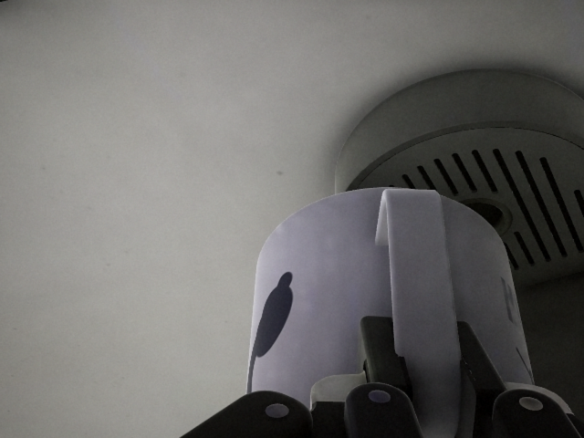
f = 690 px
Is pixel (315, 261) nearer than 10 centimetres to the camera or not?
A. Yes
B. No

B

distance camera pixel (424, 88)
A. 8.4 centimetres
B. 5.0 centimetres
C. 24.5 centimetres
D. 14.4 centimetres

C

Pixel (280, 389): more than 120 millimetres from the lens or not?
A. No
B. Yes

B

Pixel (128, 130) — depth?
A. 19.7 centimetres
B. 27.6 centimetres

B

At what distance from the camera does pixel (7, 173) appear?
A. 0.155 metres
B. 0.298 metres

B

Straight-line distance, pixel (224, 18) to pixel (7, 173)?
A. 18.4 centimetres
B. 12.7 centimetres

B

